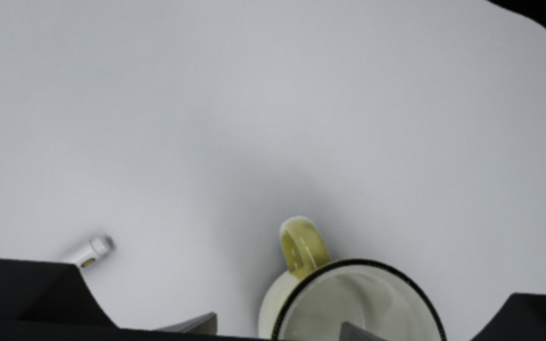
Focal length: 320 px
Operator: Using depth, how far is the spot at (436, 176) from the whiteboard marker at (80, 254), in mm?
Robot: From the spot at (436, 176) to the whiteboard marker at (80, 254) it is 295 millimeters.
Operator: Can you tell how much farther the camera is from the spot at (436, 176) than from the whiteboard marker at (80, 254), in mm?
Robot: The distance from the camera to the spot at (436, 176) minus the distance to the whiteboard marker at (80, 254) comes out to 76 millimeters.
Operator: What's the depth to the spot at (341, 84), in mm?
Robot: By my estimate, the spot at (341, 84) is 301 millimeters from the camera.
